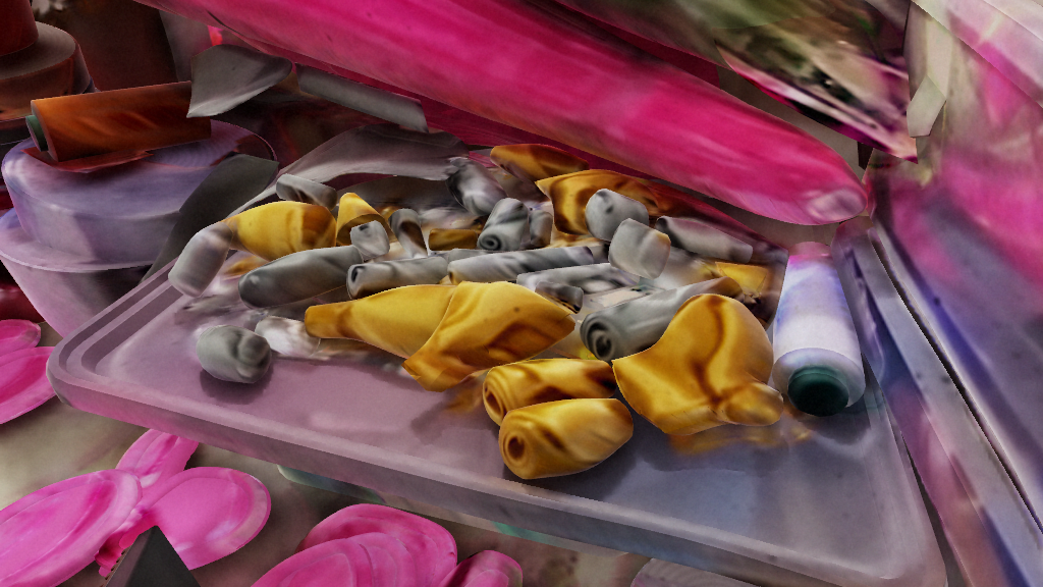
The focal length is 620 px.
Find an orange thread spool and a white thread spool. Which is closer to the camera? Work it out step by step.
Orange thread spool: at (100, 144), depth ≈ 21.5 cm
White thread spool: at (804, 316), depth ≈ 16.8 cm
Compare the depths: 16.8 < 21.5
Answer: white thread spool
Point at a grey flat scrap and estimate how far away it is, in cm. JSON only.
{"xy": [351, 150], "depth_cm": 22.7}
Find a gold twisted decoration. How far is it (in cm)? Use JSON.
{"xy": [405, 318], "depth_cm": 15.4}
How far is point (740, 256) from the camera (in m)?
0.186
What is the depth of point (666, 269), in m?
0.181
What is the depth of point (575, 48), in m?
0.199
